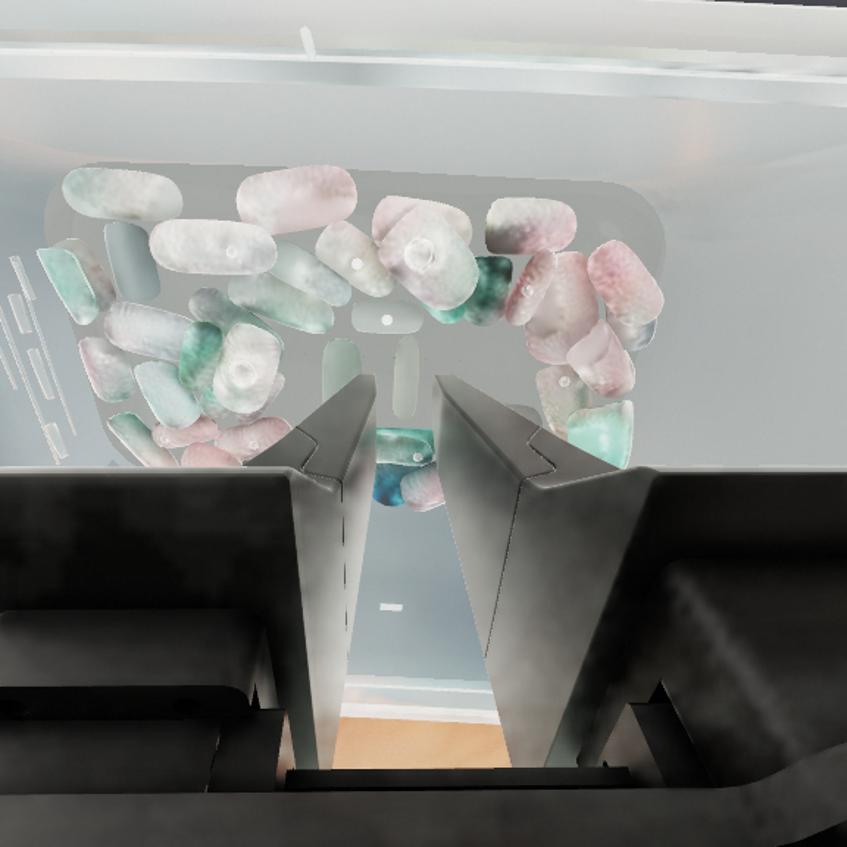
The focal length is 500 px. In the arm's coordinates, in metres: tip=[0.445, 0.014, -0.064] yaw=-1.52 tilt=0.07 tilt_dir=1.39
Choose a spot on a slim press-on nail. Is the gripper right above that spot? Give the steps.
Slim press-on nail: at (409, 378)
Spot straight below the gripper: (404, 383)
Error right in the image: about 0.001 m
Error up in the image: about 0.002 m
Image right, in the arm's axes = (cos(yaw), sin(yaw)) = (cos(-1.52), sin(-1.52)) = (0.051, -0.999)
Image up, in the arm's axes = (-sin(yaw), cos(yaw)) = (0.999, 0.051)
Move = error right * image right + error up * image up = 0.001 * (0.051, -0.999) + 0.002 * (0.999, 0.051) = (0.002, -0.001) m
Target = tip + move = (0.445, 0.014) + (0.002, -0.001) = (0.447, 0.013) m
Distance to move = sqrt(0.002^2 + (-0.001)^2) = 0.002 m
Lined up (within 0.02 m)? 0.002 < 0.02, so yes
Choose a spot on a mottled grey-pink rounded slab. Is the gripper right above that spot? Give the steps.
Mottled grey-pink rounded slab: at (515, 216)
Spot straight below the gripper: (404, 383)
Error right in the image: about 0.020 m
Error up in the image: about 0.038 m
Image right, in the arm's axes = (cos(yaw), sin(yaw)) = (cos(-1.52), sin(-1.52)) = (0.051, -0.999)
Image up, in the arm's axes = (-sin(yaw), cos(yaw)) = (0.999, 0.051)
Move = error right * image right + error up * image up = 0.020 * (0.051, -0.999) + 0.038 * (0.999, 0.051) = (0.039, -0.018) m
Target = tip + move = (0.445, 0.014) + (0.039, -0.018) = (0.484, -0.004) m
Distance to move = sqrt(0.039^2 + (-0.018)^2) = 0.043 m
Lined up (within 0.02 m)? 0.043 >= 0.02, so no
